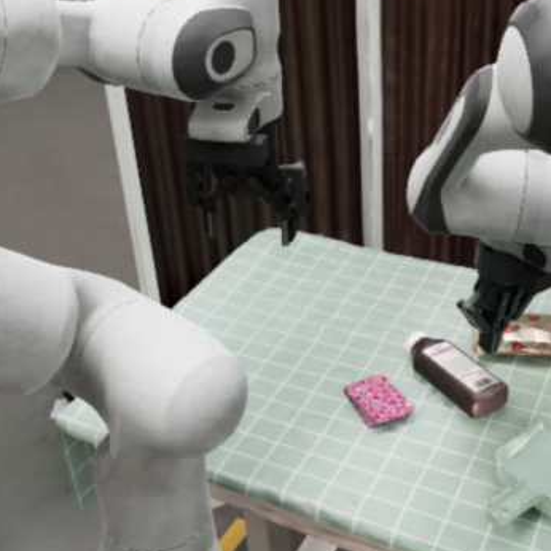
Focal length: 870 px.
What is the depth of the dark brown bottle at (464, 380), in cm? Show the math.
Physical span ≈ 14.6 cm
Opposite edges: (417, 341), (498, 409)
Apparent span = √((498 - 417)² + (409 - 341)²) = 106 px
Distance = focal length · physical span / apparent span = 870 · 14.6 / 106 = 119.8 cm
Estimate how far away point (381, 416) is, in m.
1.146
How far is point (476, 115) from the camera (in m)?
0.748
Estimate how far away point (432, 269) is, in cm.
147.6
